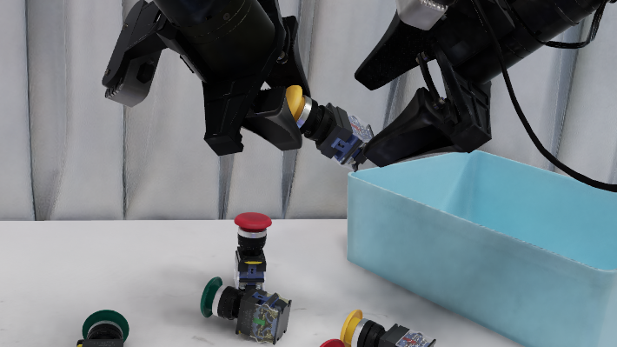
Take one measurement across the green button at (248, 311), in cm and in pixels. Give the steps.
True size ≈ 8.1 cm
Endpoints: (200, 299), (287, 322)
Size in pixels = sqrt((287 - 200)^2 + (322 - 299)^2) = 90 px
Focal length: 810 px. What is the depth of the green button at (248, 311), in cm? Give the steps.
Depth = focal length * true size / size in pixels = 810 * 8.1 / 90 = 72.9 cm
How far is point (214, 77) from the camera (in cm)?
56.5
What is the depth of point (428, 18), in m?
0.501
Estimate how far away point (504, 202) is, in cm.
101.8
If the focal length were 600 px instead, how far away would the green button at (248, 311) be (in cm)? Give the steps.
Depth = focal length * true size / size in pixels = 600 * 8.1 / 90 = 54.0 cm
